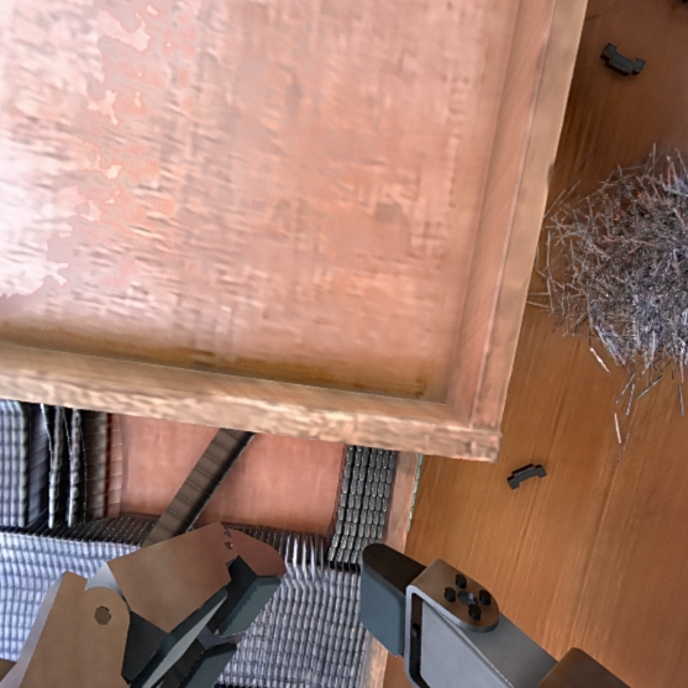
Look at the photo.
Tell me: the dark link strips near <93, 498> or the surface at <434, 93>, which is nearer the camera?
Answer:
The surface at <434, 93> sits closer.
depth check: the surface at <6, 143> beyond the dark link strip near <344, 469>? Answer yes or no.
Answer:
no
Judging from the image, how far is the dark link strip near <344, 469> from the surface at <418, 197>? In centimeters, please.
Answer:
Somewhere around 13.9 cm.
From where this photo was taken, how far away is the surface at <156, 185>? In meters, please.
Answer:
It's about 0.104 m away.
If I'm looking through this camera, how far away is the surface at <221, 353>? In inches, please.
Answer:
That's 4.7 in.
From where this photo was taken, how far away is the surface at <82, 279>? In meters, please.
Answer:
Somewhere near 0.109 m.
